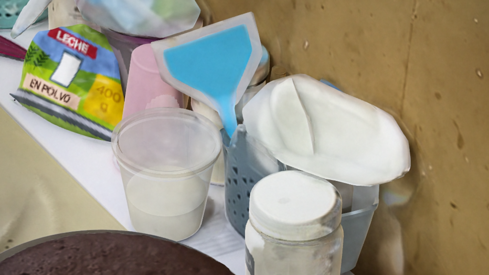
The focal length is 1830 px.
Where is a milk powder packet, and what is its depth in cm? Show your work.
Location: (77, 73)
Opposite edges: (57, 126), (96, 30)
Span in pixels = sqrt((96 - 57)**2 + (126 - 30)**2) = 104 px
Real span ~ 11.9 cm
Depth = focal length * real span / span in pixels = 1830 * 11.9 / 104 = 209.4 cm
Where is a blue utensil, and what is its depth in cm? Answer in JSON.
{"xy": [188, 63], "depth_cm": 195.6}
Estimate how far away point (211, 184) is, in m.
2.042
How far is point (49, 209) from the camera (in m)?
1.988
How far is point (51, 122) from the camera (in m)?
2.117
